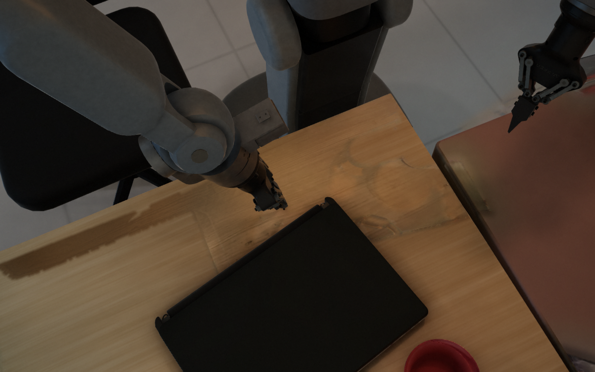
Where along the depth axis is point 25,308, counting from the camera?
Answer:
35.4 in
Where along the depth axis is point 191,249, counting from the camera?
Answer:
36.6 in
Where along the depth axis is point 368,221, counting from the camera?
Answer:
36.9 in
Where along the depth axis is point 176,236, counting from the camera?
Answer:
37.0 in
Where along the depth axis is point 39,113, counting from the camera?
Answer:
54.3 in
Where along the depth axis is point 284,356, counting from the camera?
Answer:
32.4 in
